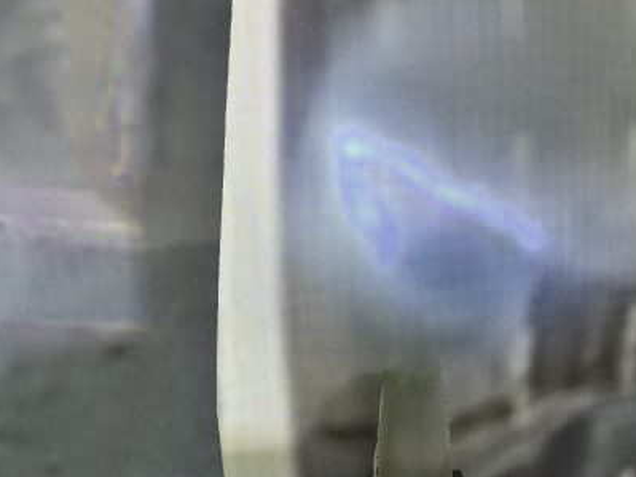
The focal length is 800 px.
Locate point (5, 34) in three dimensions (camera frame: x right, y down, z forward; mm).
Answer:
(-53, -35, 142)

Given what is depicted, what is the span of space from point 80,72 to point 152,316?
0.046 m

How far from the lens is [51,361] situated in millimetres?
157

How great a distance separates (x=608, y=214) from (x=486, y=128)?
25 millimetres

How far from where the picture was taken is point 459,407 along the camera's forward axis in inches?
4.35

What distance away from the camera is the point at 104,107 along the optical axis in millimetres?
143

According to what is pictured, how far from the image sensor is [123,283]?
0.152m

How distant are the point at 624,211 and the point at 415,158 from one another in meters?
0.036

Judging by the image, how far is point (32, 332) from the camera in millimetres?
156

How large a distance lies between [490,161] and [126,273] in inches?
2.82

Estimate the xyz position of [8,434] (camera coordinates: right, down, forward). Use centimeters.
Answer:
(-5.8, 3.6, 16.2)

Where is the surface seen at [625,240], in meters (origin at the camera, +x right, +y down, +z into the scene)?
(0.048, 0.000, 0.122)

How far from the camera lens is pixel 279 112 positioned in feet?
0.358

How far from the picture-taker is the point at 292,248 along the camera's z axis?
112 mm

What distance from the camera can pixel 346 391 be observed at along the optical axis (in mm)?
111

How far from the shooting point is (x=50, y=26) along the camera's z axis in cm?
14.0
